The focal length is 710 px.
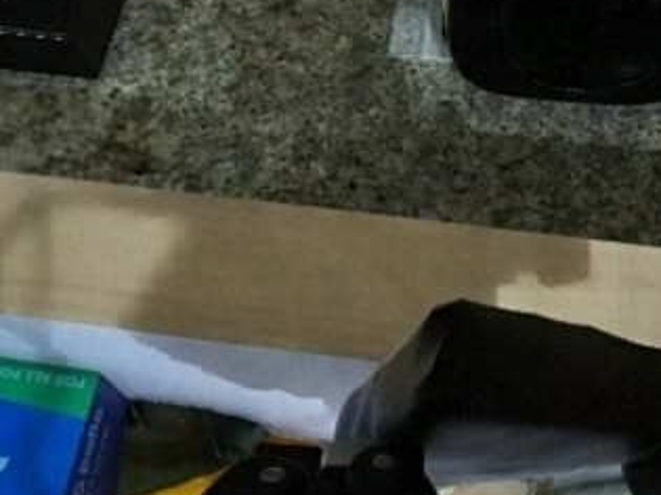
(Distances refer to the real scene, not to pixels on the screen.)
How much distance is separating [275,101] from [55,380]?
0.387m

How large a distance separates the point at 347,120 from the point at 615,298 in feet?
1.378

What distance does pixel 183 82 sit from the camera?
70.2 centimetres

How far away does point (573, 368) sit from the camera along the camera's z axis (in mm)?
117

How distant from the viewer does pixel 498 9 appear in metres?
0.539

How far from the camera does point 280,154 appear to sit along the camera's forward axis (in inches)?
25.98

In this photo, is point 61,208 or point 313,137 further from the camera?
point 313,137

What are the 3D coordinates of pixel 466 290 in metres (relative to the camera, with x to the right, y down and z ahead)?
(0.058, 0.018, 0.296)

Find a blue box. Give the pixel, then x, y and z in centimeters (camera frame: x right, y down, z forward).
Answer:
[24, 435], at (-15.0, 9.3, 35.8)

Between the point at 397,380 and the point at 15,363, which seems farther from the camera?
the point at 15,363

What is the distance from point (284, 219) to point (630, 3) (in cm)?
33.5

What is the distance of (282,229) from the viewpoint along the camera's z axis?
1.030 feet

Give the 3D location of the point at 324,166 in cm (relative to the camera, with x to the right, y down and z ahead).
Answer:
(-0.4, -7.3, 65.1)

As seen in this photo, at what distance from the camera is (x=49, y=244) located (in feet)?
1.043

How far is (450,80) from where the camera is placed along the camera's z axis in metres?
0.685

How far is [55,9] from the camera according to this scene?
2.136 ft

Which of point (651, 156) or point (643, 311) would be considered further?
point (651, 156)

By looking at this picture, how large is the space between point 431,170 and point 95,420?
1.241 feet
